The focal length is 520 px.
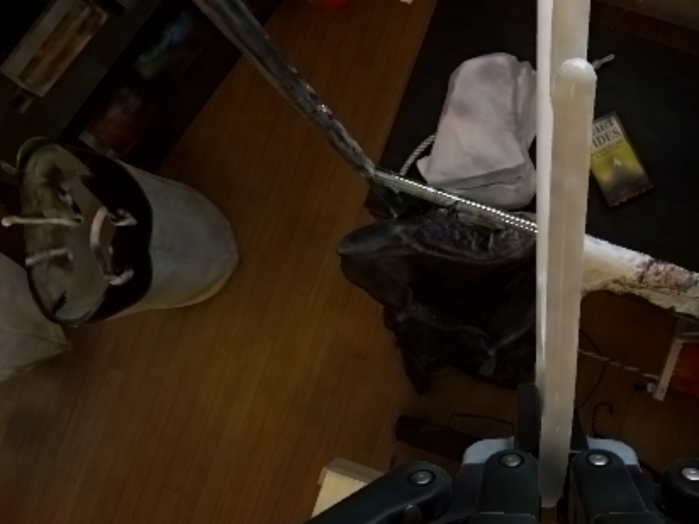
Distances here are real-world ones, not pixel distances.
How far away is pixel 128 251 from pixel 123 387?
0.585 meters

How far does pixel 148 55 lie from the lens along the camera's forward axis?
1765 millimetres

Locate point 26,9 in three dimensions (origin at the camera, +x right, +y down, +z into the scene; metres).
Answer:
(-0.597, -0.507, 1.420)

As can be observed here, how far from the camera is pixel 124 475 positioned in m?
1.818

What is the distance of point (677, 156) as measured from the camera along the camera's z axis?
3.239ft

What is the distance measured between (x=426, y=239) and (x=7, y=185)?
1250 mm

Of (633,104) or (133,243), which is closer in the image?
(633,104)

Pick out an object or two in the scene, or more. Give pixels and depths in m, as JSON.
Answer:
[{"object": "laundry basket", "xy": [116, 260], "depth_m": 1.442}, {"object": "white plastic hanger", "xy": [565, 56], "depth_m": 0.091}]

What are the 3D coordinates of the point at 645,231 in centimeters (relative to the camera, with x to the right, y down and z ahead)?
(64.2, -7.0, 98.9)

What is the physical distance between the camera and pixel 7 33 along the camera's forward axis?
142.5 cm

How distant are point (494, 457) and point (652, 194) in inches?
43.52

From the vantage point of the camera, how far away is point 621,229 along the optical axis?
1007 millimetres

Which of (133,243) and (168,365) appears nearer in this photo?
(133,243)

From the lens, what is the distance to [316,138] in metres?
1.768

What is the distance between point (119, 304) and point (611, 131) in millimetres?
1226

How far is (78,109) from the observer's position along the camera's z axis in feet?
5.616

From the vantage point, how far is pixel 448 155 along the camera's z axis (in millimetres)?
1115
